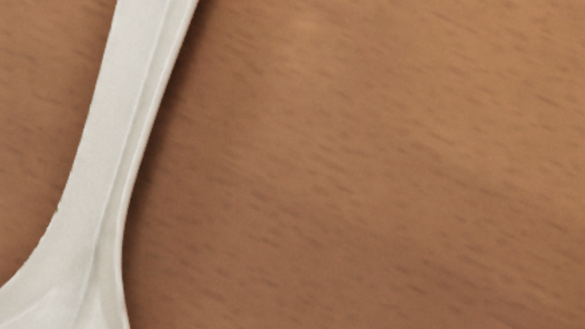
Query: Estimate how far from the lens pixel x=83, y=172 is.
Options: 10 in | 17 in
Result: 17 in
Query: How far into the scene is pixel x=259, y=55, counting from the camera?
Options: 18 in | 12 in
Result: 18 in
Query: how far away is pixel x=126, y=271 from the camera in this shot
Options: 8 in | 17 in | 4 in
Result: 17 in
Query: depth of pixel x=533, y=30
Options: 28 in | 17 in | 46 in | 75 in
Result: 17 in
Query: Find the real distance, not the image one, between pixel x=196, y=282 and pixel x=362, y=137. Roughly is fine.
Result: 1 in
